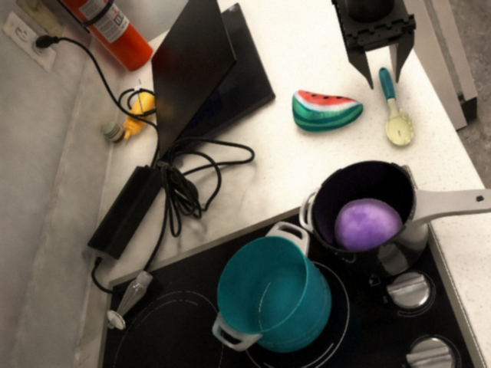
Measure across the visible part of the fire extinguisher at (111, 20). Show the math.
True span ≈ 8.3 cm
Endpoints: (95, 37), (121, 11)
Span in the image = √((121 - 95)² + (37 - 11)²) = 37 px
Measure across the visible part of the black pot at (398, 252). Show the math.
True span ≈ 11.5 cm
Endpoints: (364, 161), (424, 249)
Span in the image = √((424 - 364)² + (249 - 161)²) = 107 px
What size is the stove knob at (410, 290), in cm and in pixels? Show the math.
True span ≈ 4.1 cm
Endpoints: (396, 276), (424, 304)
Span in the image = √((424 - 396)² + (304 - 276)²) = 40 px
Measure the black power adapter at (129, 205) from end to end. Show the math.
True span ≈ 16.9 cm
Endpoints: (101, 253), (152, 168)
Span in the image = √((152 - 101)² + (253 - 168)²) = 99 px
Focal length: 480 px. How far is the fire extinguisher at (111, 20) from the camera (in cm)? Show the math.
Depth = focal length · true span / span in the image = 480 · 8.3 / 37 = 107.7 cm
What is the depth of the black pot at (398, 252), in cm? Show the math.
Depth = focal length · true span / span in the image = 480 · 11.5 / 107 = 51.6 cm
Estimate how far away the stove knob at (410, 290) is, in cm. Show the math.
Depth = focal length · true span / span in the image = 480 · 4.1 / 40 = 49.2 cm
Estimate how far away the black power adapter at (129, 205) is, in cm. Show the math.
Depth = focal length · true span / span in the image = 480 · 16.9 / 99 = 81.9 cm
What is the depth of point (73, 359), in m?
0.726
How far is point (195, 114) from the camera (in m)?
0.817
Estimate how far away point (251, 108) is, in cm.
82.9
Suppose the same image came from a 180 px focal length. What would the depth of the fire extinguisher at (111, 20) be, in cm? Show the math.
Depth = focal length · true span / span in the image = 180 · 8.3 / 37 = 40.4 cm
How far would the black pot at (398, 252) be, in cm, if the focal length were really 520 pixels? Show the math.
Depth = focal length · true span / span in the image = 520 · 11.5 / 107 = 55.9 cm
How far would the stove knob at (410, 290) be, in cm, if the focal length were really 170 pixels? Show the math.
Depth = focal length · true span / span in the image = 170 · 4.1 / 40 = 17.4 cm
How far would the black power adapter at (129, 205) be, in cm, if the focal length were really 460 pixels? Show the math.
Depth = focal length · true span / span in the image = 460 · 16.9 / 99 = 78.5 cm
